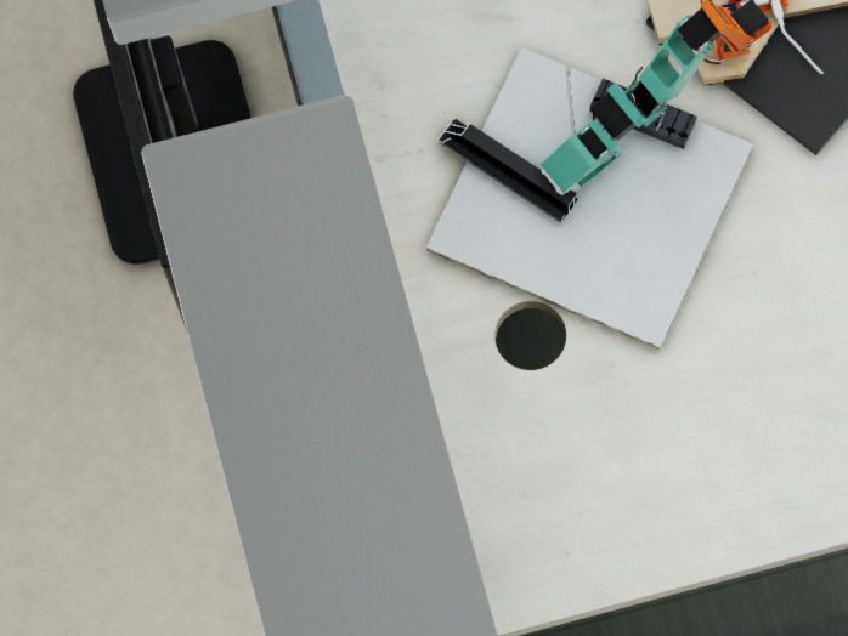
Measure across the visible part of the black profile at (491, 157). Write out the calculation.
Physical size ≈ 17.8 cm
Opposite edges: (445, 127), (571, 209)
Apparent size = √((571 - 445)² + (209 - 127)²) = 150 px
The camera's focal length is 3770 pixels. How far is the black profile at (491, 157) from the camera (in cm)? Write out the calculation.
Depth = focal length × physical size / apparent size = 3770 × 17.8 / 150 = 447.4 cm
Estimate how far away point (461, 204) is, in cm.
426.8
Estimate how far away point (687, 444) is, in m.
4.22
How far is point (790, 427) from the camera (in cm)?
422.3
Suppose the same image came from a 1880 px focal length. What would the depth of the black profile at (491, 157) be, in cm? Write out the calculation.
Depth = focal length × physical size / apparent size = 1880 × 17.8 / 150 = 223.1 cm
